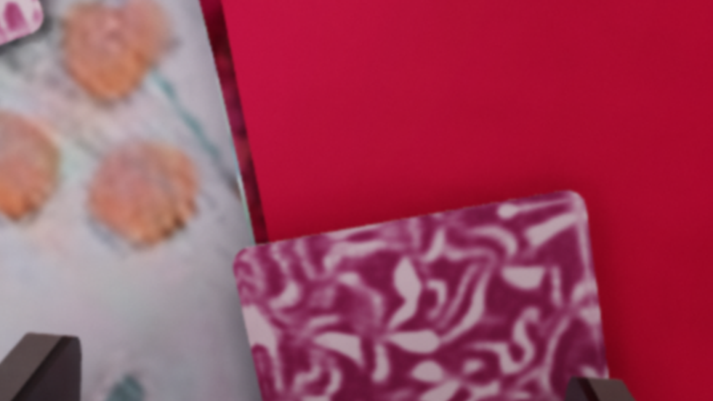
Query: Depth order question: does pixel (481,97) come after pixel (156,273) going away from the camera? Return a boolean.
Result: false
Query: does pixel (287,353) sit further than 20 centimetres away from the lens
Return a boolean.
Result: false
Query: Find the depth of pixel (37,5). I need it in cm. Roughly is fine. Don't use digits.
Result: eighteen centimetres
Query: how far away is pixel (204,101) from the camera in this shot
I need it in cm. Roughly is fine. Don't use digits.
Result: nineteen centimetres
Query: How far away does pixel (242,281) sit from the point where this was shot? I need it in cm. Roughly is fine. Don't use digits.
Result: seventeen centimetres
Query: Report the depth value at pixel (8,34). I need it in cm. Roughly is fine. Don't use digits.
Result: eighteen centimetres
Query: How far do you reckon pixel (156,273) is from pixel (37,5)? I need it in cm. Roughly is fine. Don't use digits.
Result: five centimetres
